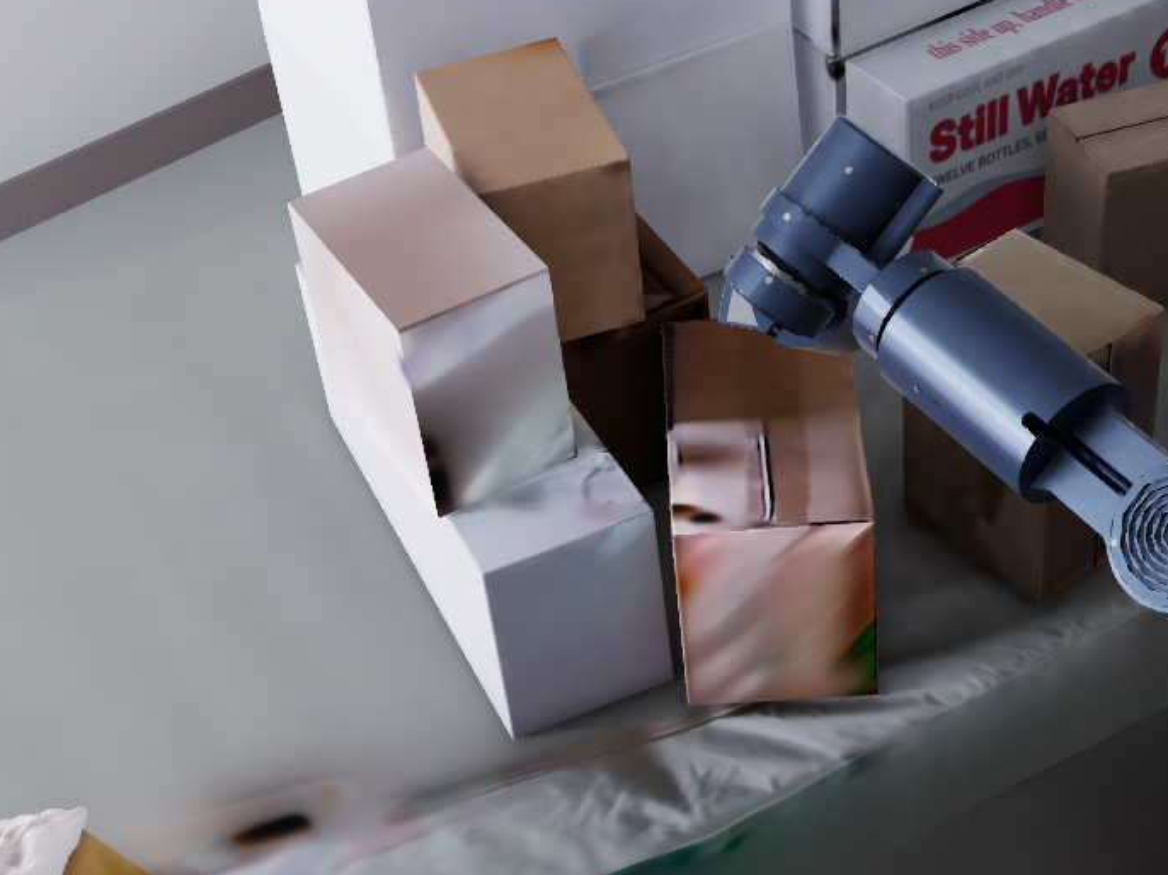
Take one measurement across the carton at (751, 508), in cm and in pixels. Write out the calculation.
Physical size ≈ 13.3 cm
Opposite edges: (671, 513), (873, 502)
Size in pixels = √((873 - 671)² + (513 - 502)²) = 202 px
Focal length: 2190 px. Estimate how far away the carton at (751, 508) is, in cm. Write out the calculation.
Distance = focal length · physical size / size in pixels = 2190 · 13.3 / 202 = 144.2 cm
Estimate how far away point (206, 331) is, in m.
1.986
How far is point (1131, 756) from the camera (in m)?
2.103
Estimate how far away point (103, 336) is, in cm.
200.2
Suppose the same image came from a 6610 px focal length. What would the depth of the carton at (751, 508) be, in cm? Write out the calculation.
Distance = focal length · physical size / size in pixels = 6610 · 13.3 / 202 = 435.2 cm
